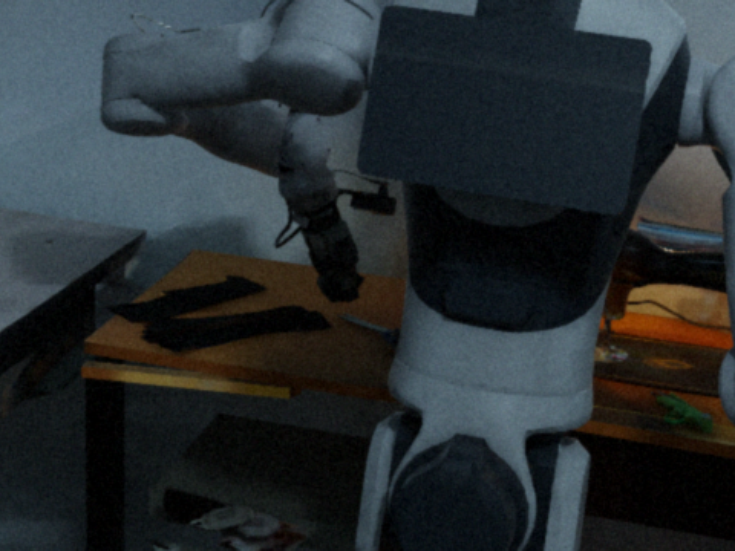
Measure point (218, 28) to point (564, 253), straight line.
[A] 1.1m
[B] 0.5m
Answer:
B
I want to know how far point (622, 138) is from the camera.
[A] 1.0m
[B] 1.7m
Answer:
B
What's the depth to point (585, 322)?
[A] 1.8m
[B] 3.1m
[C] 8.6m
[D] 5.2m
Answer:
A
Say the depth of point (218, 28).
[A] 1.0m
[B] 2.0m
Answer:
B
From point (472, 193), how far is point (720, 109)? (in meters)
Answer:
0.3m
Quick one: depth of point (532, 346)?
[A] 1.8m
[B] 4.4m
[C] 2.8m
[D] 6.9m
Answer:
A
Camera-to-point (564, 253) range?
[A] 5.2m
[B] 1.8m
[C] 3.0m
Answer:
B
